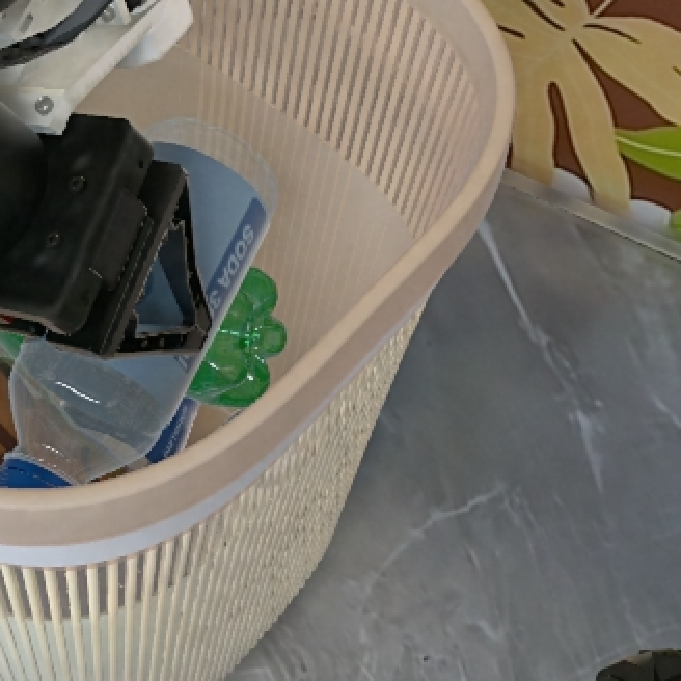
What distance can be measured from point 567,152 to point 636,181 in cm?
4.0

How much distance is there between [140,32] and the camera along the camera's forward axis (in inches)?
18.73

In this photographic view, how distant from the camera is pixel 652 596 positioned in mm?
692

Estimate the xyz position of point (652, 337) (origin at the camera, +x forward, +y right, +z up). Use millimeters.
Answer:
(770, 159, 1)

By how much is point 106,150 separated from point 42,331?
2.28 inches

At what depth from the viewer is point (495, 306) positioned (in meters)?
0.770

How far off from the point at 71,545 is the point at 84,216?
3.88 inches

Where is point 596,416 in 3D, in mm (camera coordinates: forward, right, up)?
(741, 126, -38)

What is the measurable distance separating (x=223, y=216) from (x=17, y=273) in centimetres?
10.9

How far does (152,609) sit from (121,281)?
107 millimetres

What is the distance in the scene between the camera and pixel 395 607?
0.675 meters

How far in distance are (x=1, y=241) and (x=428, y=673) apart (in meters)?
0.324

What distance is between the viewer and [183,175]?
1.490ft

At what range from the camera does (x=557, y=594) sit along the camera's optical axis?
68.7cm

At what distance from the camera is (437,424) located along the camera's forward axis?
728mm

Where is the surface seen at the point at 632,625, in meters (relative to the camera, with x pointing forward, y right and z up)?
(0.683, 0.132, -0.130)

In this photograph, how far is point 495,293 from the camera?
2.538 feet

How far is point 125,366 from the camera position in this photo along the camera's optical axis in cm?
49.0
